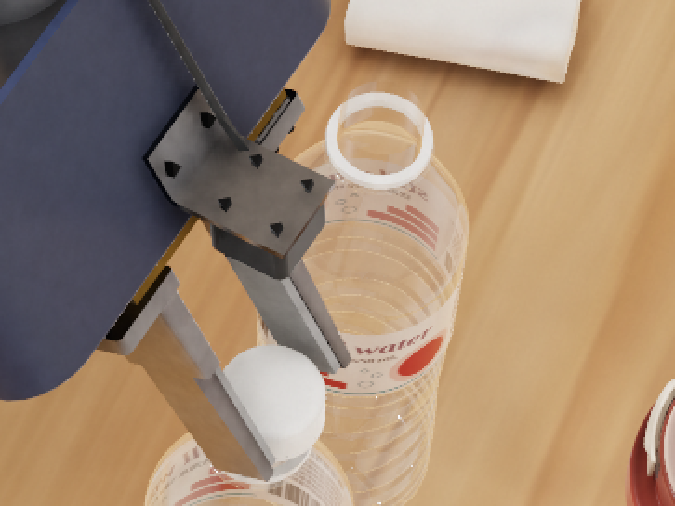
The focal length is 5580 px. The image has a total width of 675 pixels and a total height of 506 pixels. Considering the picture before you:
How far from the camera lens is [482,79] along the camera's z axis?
1.902 metres

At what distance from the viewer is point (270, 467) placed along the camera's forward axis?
156.6cm

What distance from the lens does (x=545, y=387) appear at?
184.4 centimetres

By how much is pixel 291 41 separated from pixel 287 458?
0.128 m

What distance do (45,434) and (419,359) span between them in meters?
0.164

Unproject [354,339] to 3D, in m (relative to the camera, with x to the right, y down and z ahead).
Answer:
(0.005, 0.026, 1.692)

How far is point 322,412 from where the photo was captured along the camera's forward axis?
62.00 inches

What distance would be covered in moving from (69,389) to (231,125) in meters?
0.354

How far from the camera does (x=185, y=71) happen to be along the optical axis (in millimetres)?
1488

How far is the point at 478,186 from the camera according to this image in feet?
6.170

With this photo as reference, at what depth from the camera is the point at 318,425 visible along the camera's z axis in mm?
1576

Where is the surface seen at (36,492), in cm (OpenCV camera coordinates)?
(-9.8, 7.7, 181.3)

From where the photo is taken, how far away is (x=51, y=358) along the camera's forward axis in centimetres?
146.9

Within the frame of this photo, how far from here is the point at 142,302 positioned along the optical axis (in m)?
1.499

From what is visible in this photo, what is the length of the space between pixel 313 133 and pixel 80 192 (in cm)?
42.9

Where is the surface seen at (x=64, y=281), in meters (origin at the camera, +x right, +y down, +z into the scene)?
(-0.072, 0.008, 1.464)
